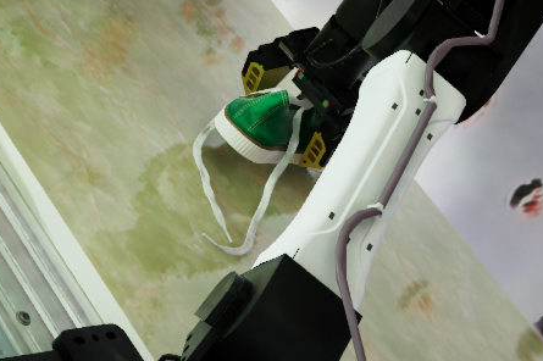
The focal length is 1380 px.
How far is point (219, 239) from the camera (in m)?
1.22
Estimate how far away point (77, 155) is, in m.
1.16
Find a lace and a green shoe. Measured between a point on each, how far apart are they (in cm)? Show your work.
Lace: pixel (255, 218), depth ≈ 129.5 cm
Green shoe: pixel (240, 118), depth ≈ 128.1 cm
Gap in the image plane ≈ 9.5 cm
Depth gap = 129.5 - 128.1 = 1.4 cm
Straight-line distance = √(gap in the image plane² + depth gap²) = √(9.5² + 1.4²) = 9.6 cm
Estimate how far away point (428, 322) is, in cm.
139.6
